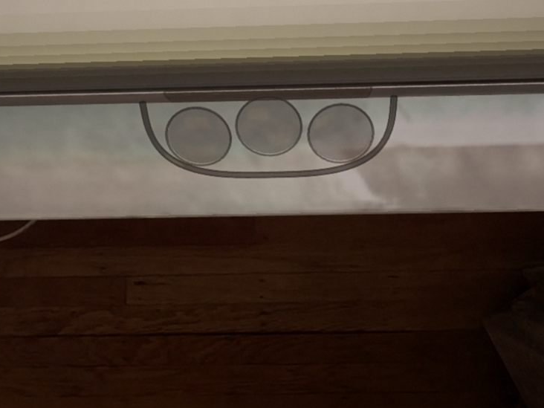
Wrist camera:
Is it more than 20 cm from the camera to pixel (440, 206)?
Yes.
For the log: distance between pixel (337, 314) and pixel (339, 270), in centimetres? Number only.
7.6
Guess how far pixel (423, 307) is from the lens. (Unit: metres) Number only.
1.131
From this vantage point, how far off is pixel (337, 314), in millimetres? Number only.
1137
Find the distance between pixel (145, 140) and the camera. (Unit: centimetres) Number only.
36.7
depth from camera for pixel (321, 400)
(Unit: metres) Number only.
1.136
